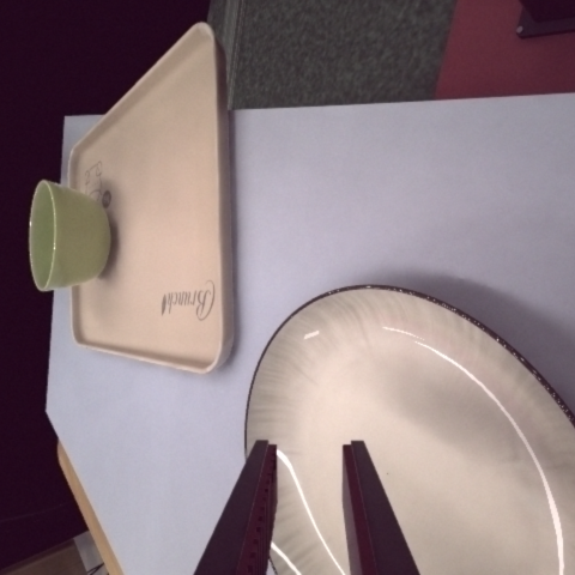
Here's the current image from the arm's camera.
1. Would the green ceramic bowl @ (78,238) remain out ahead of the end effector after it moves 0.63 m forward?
No.
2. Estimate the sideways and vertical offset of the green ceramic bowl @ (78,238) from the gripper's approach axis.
The gripper should go 0.245 m to the left and 0.095 m up.
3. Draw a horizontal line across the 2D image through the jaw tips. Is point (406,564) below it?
Yes.
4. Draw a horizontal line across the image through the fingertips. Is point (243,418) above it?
Yes.
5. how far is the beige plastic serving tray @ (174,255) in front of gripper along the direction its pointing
0.230 m forward.
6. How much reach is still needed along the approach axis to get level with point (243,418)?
Roughly 0.151 m ahead of the tips.
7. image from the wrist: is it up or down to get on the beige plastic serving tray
Move up in the image.
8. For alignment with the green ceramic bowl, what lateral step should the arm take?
Approximately 0.245 m to the left.
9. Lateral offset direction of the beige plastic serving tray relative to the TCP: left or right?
Left, that's it.
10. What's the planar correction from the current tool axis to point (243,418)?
To center point (243,418) on the tool axis, the gripper moves 0.049 m to the left and 0.041 m down.
